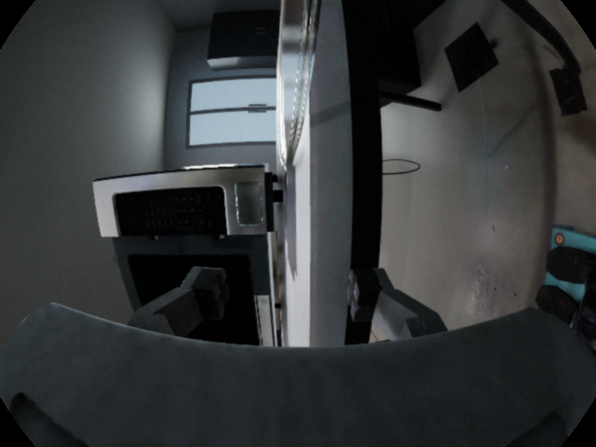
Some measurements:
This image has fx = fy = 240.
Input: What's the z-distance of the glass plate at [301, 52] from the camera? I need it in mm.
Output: 79
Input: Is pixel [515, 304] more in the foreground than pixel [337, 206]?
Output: No.
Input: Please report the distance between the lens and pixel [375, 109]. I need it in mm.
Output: 164
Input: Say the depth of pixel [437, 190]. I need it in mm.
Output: 1001
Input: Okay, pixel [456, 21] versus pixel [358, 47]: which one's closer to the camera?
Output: pixel [358, 47]
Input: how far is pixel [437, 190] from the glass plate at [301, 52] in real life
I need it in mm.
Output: 1142
